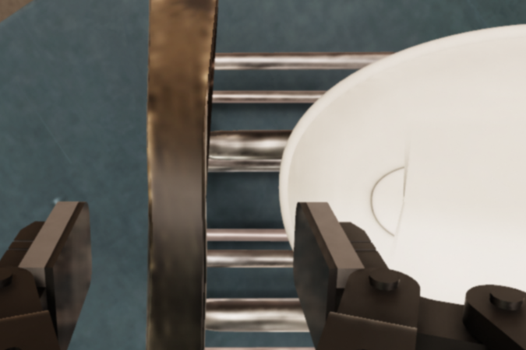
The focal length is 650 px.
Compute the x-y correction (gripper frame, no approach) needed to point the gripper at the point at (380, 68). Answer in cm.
Right 5.3 cm, up 3.5 cm
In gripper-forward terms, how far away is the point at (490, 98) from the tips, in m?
0.033 m
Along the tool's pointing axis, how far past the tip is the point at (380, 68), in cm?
4.2 cm
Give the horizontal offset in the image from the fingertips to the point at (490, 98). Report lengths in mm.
Right 81 mm
